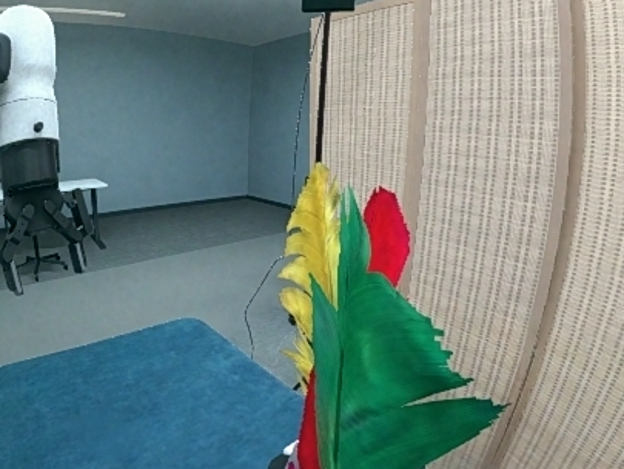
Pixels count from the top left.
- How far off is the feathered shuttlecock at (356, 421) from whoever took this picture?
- 72 mm
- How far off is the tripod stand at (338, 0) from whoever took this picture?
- 876 mm
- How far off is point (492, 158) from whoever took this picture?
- 826 mm
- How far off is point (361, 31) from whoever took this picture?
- 1111 mm
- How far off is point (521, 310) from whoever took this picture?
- 808 mm
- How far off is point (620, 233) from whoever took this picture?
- 563 mm
